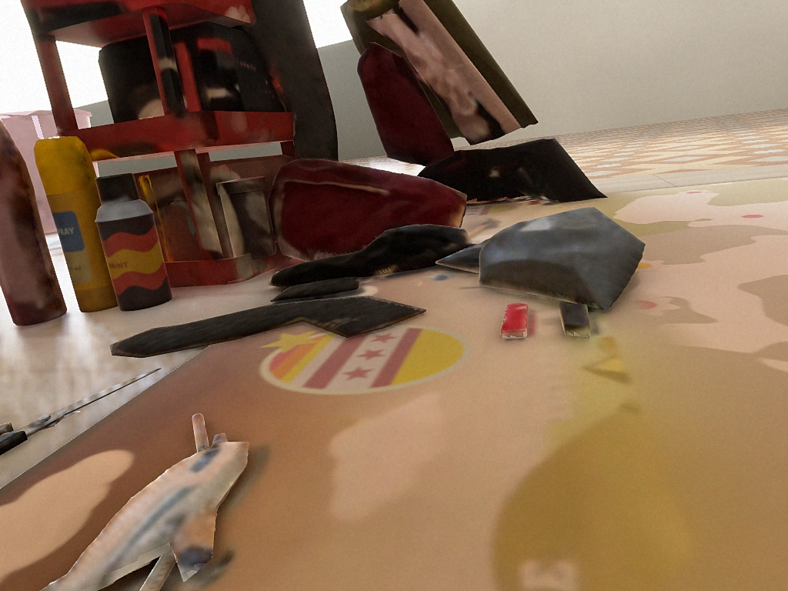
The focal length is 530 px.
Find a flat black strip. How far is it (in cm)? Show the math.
Location: (339, 322)
Edge pixels: (124, 338), (424, 309)
Size in pixels = sqrt((424 - 124)^2 + (338 - 309)^2) = 301 px
Actual size ≈ 30.6 cm
Depth = focal length * actual size / size in pixels = 530 * 30.6 / 301 = 53.9 cm
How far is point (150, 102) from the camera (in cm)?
75.7
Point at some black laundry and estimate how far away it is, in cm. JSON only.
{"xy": [388, 251], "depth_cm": 65.9}
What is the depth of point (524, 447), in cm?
27.3
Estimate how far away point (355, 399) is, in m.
0.35
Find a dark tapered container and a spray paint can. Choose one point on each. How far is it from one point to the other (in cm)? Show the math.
Dark tapered container: at (253, 229), depth ≈ 73.1 cm
Spray paint can: at (141, 269), depth ≈ 64.8 cm
Gap in the image plane ≈ 12.9 cm
Depth gap = 73.1 - 64.8 = 8.3 cm
Total distance = sqrt(gap in the image plane^2 + depth gap^2) = sqrt(12.9^2 + 8.3^2) = 15.3 cm
